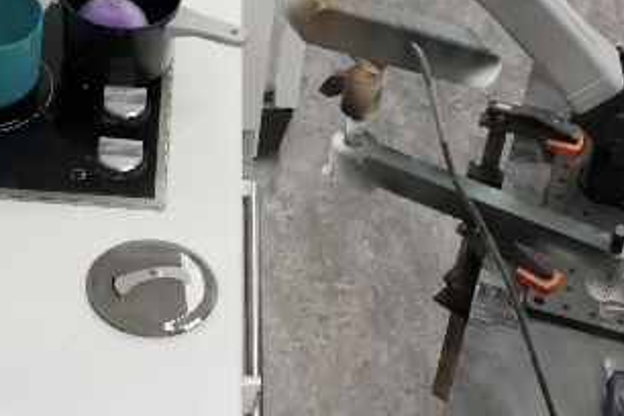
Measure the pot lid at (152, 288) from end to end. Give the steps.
Actual size ≈ 11.2 cm
Endpoints: (85, 288), (218, 288)
Apparent size = 218 − 85 = 133 px
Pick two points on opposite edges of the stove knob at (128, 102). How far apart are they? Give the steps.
Actual size ≈ 4.2 cm
Endpoints: (101, 102), (146, 102)
Apparent size = 146 − 101 = 45 px
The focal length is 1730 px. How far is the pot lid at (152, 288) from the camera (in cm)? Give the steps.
Distance from the camera = focal length × actual size / apparent size = 1730 × 11.2 / 133 = 145.7 cm
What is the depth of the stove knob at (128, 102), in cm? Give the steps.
Distance from the camera = focal length × actual size / apparent size = 1730 × 4.2 / 45 = 161.5 cm
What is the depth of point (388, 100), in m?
3.11
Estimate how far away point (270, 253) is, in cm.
276.7
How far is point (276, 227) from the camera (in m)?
2.82
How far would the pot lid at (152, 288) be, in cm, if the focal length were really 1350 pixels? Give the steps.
Distance from the camera = focal length × actual size / apparent size = 1350 × 11.2 / 133 = 113.7 cm
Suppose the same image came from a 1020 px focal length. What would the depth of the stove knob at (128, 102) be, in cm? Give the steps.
Distance from the camera = focal length × actual size / apparent size = 1020 × 4.2 / 45 = 95.2 cm
